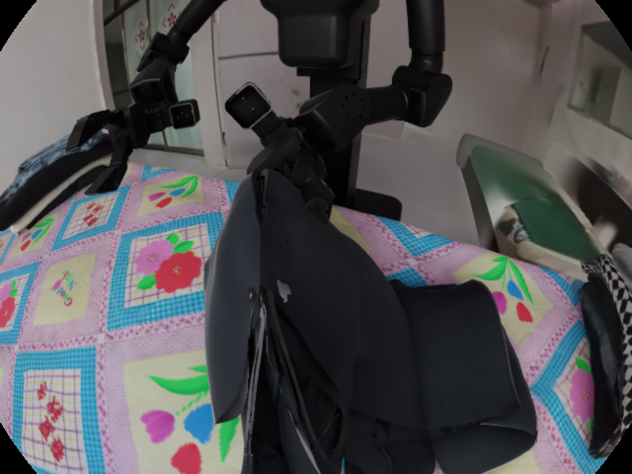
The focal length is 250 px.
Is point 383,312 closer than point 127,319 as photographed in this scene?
Yes

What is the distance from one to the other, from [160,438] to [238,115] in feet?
1.309

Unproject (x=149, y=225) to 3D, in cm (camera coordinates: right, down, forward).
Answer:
(-32.4, -2.2, 41.8)

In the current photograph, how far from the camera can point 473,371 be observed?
0.185m

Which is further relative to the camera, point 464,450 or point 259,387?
point 464,450

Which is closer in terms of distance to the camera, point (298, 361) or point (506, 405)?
point (298, 361)

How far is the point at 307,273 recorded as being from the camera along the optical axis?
5.88 inches

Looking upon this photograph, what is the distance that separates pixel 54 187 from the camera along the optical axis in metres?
0.438

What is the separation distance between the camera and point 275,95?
5.631ft

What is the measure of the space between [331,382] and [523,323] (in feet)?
1.073

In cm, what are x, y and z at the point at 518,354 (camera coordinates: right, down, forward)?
(26.8, 15.4, 23.1)

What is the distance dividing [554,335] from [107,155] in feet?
3.834

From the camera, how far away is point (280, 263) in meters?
0.136

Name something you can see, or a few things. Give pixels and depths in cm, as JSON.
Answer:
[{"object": "blue-grey folded garment", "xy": [56, 151], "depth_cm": 42.0}, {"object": "dark folded garment", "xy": [323, 320], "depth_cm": 14.8}]

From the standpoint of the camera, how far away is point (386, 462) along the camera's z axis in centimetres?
13.3

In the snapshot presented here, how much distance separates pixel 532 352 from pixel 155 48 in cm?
105.6

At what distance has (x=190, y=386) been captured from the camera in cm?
21.8

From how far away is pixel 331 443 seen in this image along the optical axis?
0.382ft
